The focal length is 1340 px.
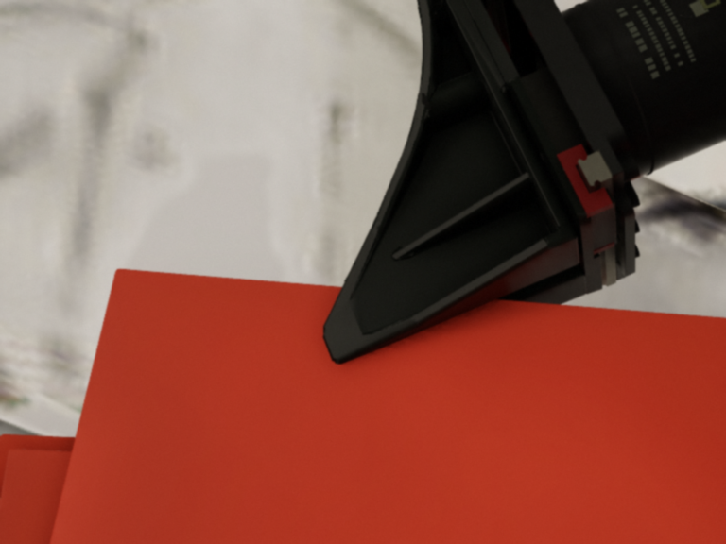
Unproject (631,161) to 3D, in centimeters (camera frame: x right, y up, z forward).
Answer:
(7.5, 3.1, 37.5)

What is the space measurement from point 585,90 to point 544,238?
0.044m

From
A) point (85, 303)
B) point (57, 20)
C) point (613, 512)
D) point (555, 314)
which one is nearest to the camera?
point (613, 512)

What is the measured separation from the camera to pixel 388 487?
0.380 m

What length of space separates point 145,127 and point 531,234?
29.5 centimetres

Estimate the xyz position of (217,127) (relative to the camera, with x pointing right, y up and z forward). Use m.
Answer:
(-0.069, 0.069, 0.640)

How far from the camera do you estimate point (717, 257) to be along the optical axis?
24.48 inches

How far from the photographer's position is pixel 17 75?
0.649 m

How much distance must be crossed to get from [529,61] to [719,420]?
5.64 inches

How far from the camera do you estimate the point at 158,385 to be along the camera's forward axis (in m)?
0.404

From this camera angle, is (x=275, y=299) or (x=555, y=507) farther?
(x=275, y=299)

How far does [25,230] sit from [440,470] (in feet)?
1.013

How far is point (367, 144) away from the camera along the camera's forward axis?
638 millimetres

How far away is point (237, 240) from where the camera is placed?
0.618m

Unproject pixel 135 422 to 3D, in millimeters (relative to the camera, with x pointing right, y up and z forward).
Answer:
(-68, -45, 400)

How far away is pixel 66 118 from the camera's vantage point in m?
0.641

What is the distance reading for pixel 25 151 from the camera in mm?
635

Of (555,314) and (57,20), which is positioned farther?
(57,20)

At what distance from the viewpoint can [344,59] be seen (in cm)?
65.7

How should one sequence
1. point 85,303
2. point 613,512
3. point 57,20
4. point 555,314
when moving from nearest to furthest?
point 613,512, point 555,314, point 85,303, point 57,20

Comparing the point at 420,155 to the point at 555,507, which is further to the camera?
the point at 420,155

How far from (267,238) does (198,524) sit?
250 mm

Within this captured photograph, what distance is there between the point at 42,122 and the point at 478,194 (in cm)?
30.6
